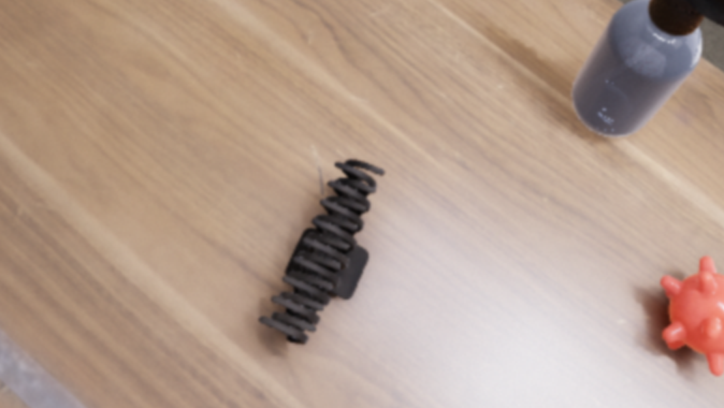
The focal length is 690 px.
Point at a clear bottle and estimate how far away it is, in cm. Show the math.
Location: (605, 100)
Edges: (594, 46), (671, 95)
Size in the image = √((671 − 594)² + (95 − 46)²) = 91 px
Real size ≈ 5.9 cm
Distance from the camera = focal length × real size ÷ size in the image = 690 × 5.9 ÷ 91 = 44.7 cm
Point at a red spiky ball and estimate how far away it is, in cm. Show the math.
Location: (723, 328)
Edges: (710, 256), (715, 375)
Size in the image = √((715 − 710)² + (375 − 256)²) = 119 px
Real size ≈ 7.3 cm
Distance from the camera = focal length × real size ÷ size in the image = 690 × 7.3 ÷ 119 = 42.3 cm
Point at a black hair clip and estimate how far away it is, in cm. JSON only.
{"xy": [324, 262], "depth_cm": 39.7}
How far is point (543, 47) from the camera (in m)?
0.547
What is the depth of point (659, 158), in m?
0.516
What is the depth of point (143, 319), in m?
0.416
